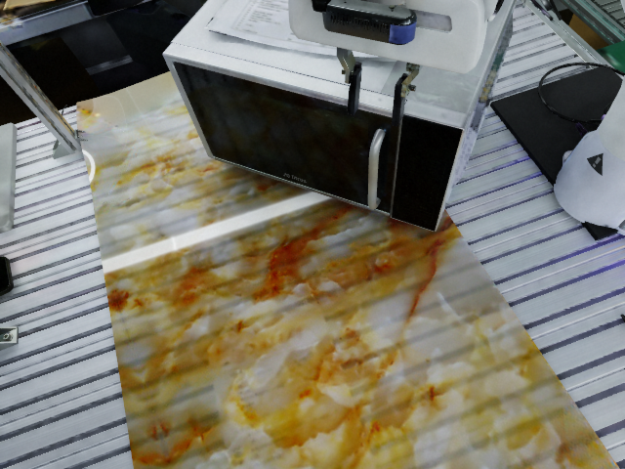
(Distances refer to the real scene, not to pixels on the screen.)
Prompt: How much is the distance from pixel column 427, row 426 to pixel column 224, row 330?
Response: approx. 13.2 inches

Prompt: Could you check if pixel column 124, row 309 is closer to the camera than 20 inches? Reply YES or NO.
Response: NO

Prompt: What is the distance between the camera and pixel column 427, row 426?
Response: approx. 24.4 inches

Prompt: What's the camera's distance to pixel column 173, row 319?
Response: approx. 29.2 inches

